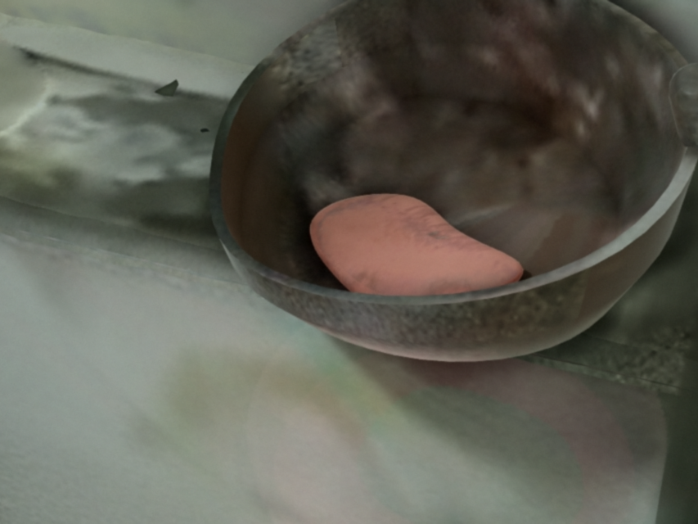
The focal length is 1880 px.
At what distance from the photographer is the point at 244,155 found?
0.426 metres

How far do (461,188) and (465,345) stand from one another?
59 mm

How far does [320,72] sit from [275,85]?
13 millimetres

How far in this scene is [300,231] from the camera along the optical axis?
421mm

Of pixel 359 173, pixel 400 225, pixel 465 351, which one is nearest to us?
pixel 465 351

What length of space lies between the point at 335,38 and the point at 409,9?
0.019m

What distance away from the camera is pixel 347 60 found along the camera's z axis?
0.446 meters

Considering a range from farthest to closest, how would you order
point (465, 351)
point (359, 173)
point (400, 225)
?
point (359, 173)
point (400, 225)
point (465, 351)

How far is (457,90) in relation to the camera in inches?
17.51

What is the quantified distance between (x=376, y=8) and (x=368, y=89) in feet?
0.063

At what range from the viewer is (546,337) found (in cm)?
38.0

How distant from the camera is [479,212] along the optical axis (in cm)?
41.9

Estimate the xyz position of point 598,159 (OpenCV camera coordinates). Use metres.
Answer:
(0.056, -0.023, 0.420)

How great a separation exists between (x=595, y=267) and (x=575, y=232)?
0.046m

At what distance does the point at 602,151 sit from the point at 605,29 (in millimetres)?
27

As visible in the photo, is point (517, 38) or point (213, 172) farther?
point (517, 38)

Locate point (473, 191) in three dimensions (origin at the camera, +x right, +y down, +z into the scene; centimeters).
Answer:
(2.8, -1.6, 42.4)

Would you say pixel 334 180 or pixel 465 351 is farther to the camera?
pixel 334 180

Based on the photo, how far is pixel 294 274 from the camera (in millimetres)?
409

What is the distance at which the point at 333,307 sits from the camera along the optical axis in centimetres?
37.7

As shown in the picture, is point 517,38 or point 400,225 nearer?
point 400,225

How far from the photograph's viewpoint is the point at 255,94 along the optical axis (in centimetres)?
43.2

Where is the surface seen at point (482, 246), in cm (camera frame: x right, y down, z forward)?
(2.8, -0.3, 40.0)
